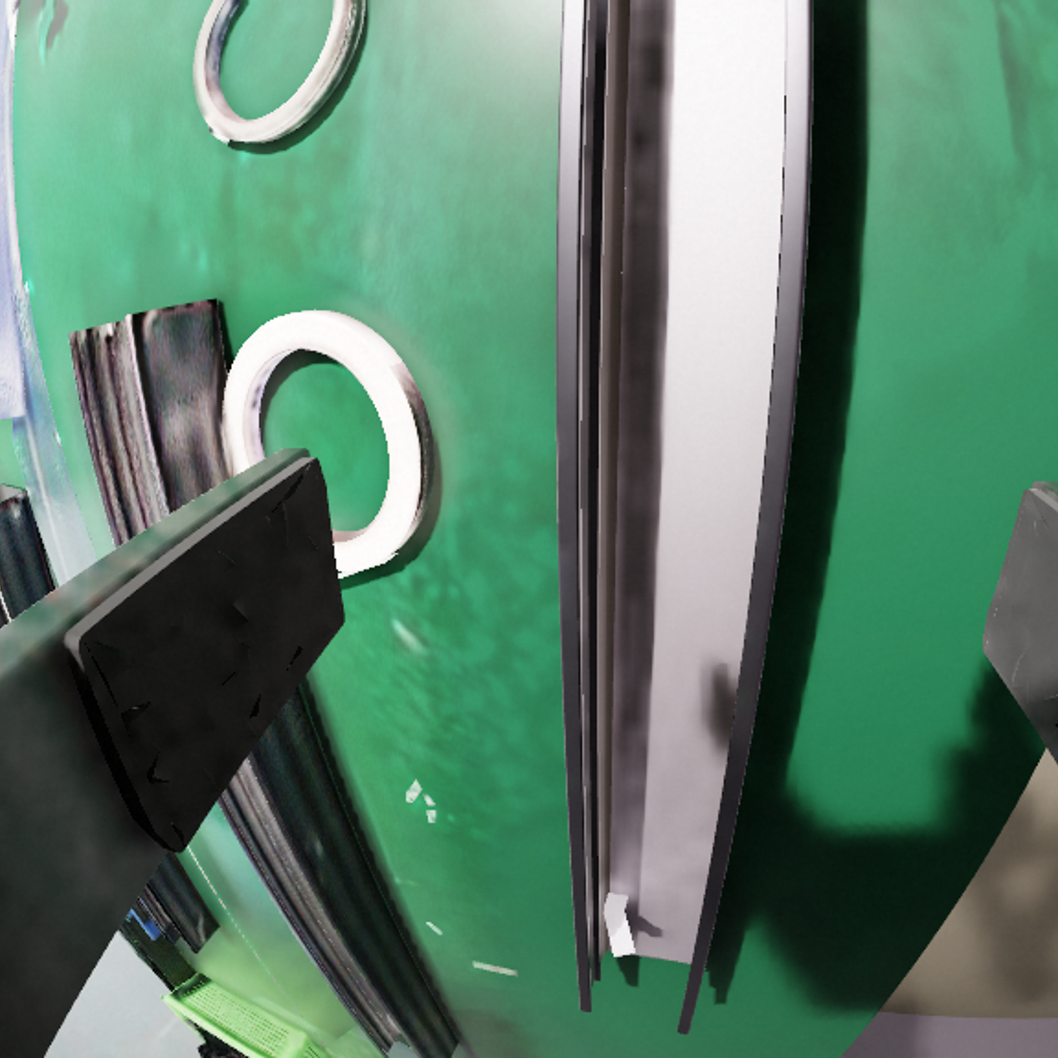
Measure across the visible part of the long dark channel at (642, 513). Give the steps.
Real size ≈ 5.8 cm
Edge pixels: (556, 512), (783, 517)
Size in pixels = √((783 - 556)² + (517 - 512)²) = 227 px
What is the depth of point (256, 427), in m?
0.246
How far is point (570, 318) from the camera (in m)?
0.150
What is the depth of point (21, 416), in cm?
30.6
